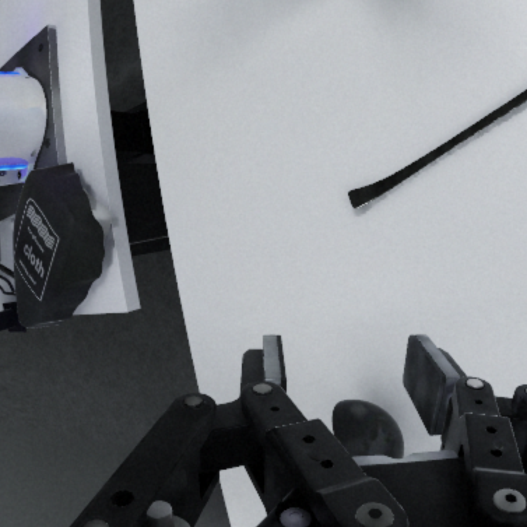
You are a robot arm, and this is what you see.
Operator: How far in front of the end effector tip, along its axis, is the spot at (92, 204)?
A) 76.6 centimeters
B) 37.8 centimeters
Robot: B)
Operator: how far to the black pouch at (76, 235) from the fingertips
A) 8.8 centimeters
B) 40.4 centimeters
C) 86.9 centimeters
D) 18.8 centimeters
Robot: B)
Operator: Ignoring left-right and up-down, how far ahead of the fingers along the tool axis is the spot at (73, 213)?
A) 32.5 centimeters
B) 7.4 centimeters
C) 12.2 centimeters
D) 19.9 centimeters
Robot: A)
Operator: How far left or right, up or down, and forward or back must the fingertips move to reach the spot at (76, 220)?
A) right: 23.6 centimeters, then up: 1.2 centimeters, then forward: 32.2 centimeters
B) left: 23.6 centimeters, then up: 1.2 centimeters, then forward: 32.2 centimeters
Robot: B)
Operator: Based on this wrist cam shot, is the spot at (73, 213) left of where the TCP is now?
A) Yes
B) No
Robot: A)
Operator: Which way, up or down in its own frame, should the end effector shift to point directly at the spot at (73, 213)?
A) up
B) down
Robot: A)
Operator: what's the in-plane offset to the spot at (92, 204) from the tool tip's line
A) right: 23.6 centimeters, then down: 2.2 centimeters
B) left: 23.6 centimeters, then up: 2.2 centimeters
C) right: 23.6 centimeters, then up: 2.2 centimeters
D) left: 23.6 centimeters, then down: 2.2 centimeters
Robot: B)
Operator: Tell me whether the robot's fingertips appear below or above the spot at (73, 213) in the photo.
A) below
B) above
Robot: A)
